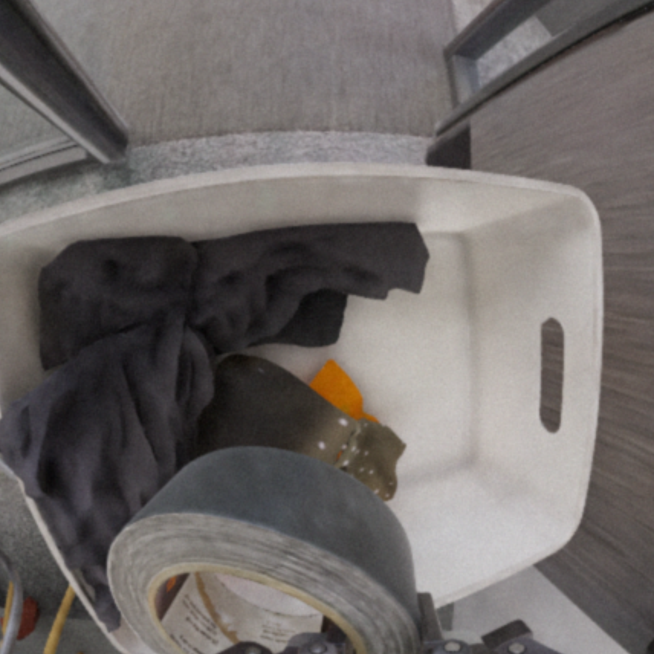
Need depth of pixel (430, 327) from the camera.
About 361 mm.
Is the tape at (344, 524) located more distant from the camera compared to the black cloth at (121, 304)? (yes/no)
No.
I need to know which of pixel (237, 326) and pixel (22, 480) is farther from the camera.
Pixel (237, 326).
